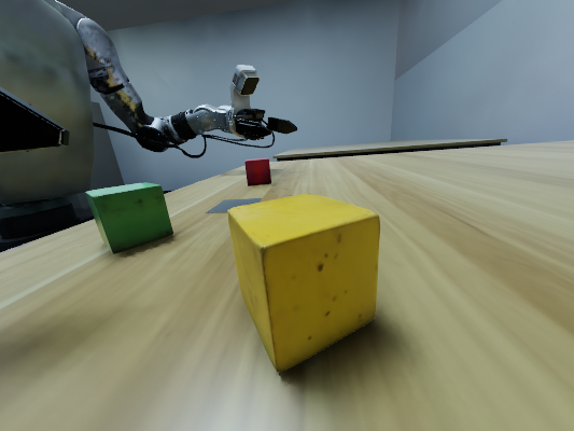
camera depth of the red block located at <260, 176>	0.35 metres
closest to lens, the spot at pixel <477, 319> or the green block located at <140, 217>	The spot at pixel <477, 319>
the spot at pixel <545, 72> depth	1.27 metres
